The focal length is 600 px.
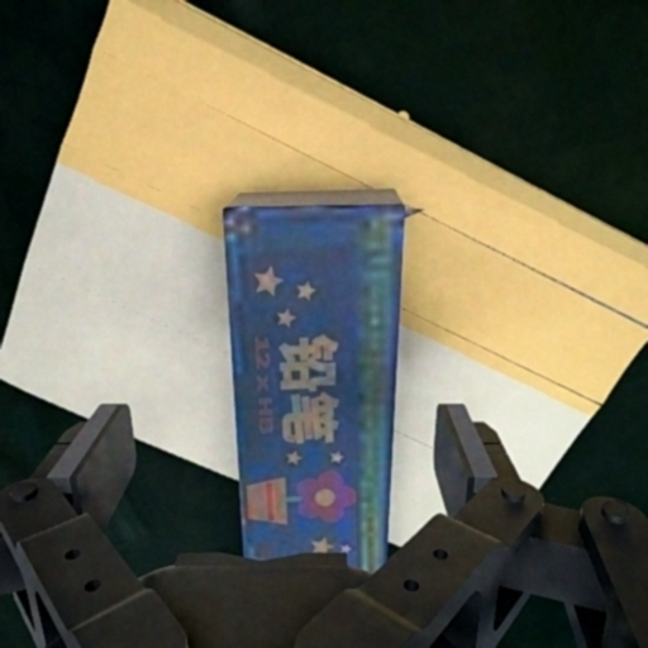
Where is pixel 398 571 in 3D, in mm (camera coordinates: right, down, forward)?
(12, 40, 97)

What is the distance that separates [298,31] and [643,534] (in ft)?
0.550

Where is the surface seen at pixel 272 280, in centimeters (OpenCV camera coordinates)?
(-1.6, -1.3, 18.3)

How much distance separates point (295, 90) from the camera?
190 mm

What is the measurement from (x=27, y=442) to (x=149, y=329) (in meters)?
0.079

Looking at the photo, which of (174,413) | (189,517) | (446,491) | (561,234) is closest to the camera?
(446,491)

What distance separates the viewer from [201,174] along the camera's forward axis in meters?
0.201

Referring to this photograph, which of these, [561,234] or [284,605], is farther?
[561,234]

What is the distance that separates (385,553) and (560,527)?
11.3 cm

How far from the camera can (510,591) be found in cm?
12.5

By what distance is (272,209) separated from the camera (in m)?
0.175

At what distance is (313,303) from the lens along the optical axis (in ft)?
0.609

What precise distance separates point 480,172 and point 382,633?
154 mm

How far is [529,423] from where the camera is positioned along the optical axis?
0.756 feet

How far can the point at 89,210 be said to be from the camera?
0.206 meters

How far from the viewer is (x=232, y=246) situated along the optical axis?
0.179 metres

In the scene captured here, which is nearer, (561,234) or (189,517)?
(561,234)
